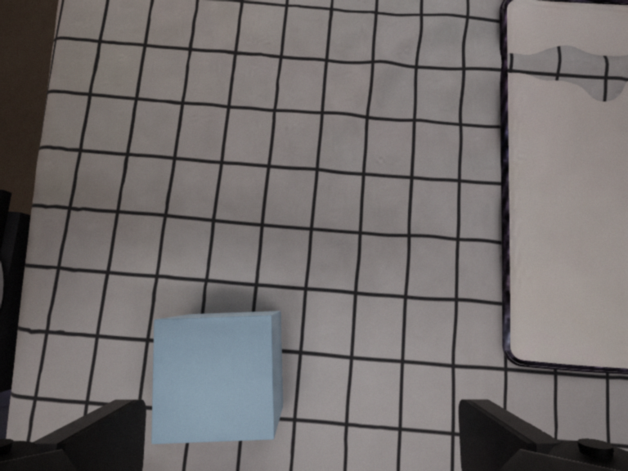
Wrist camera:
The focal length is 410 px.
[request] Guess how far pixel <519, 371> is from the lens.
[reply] 304 millimetres
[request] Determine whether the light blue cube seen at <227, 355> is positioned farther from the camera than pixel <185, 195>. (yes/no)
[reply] no
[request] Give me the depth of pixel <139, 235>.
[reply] 318 millimetres
